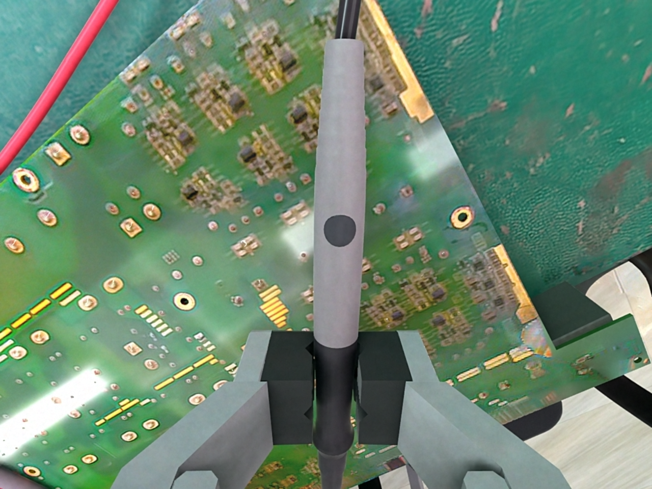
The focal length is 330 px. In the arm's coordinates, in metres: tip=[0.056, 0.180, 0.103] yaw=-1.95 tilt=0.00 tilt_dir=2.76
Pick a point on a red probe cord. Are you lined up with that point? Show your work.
Red probe cord: pixel (26, 126)
Where the gripper would land: (331, 271)
Gap right in the picture ≈ -0.102 m
Gap up in the picture ≈ 0.049 m
Picture right, in the arm's axes = (cos(yaw), sin(yaw)) = (cos(-1.95), sin(-1.95)) = (-0.370, -0.929)
Picture up, in the arm's axes = (-sin(yaw), cos(yaw)) = (0.929, -0.370)
Move = gap right × picture right + gap up × picture up = -0.102 × (-0.370, -0.929) + 0.049 × (0.929, -0.370) = (0.083, 0.077) m
New position = tip + move = (0.056, 0.180) + (0.083, 0.077) = (0.139, 0.257) m
Distance to move = √(0.083² + 0.077²) = 0.113 m
Lined up (within 0.02 m)? 0.113 ≥ 0.02, so no
